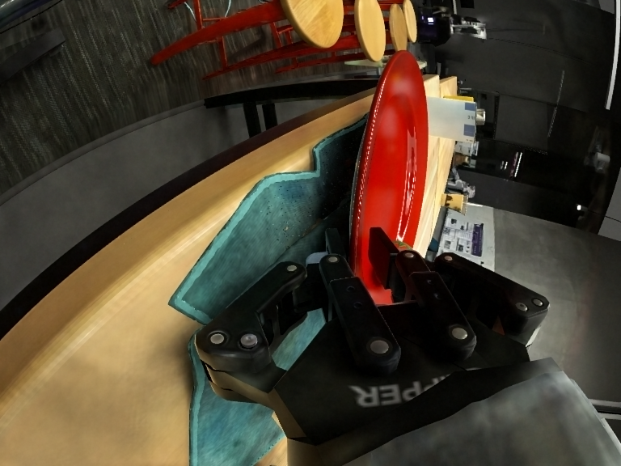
**Question:** Next, the distance between the surface at x=29, y=213 and the cup seen at x=449, y=112. A rough figure will do. Say it as you would aloud.
**Answer:** one hundred fifteen centimetres

**Question:** Next, the distance between the stool seen at x=310, y=14 and the surface at x=326, y=221. A rough figure will do. Say it as you would aloud.
**Answer:** seventy-one centimetres

**Question:** Next, the distance between the surface at x=142, y=397 and the surface at x=240, y=318. A rough figure will do. Say it as you would aloud.
**Answer:** five centimetres

**Question:** Next, the distance between the surface at x=261, y=21 and the surface at x=247, y=345. A rough figure will do. Say it as you would aloud.
**Answer:** eighty centimetres

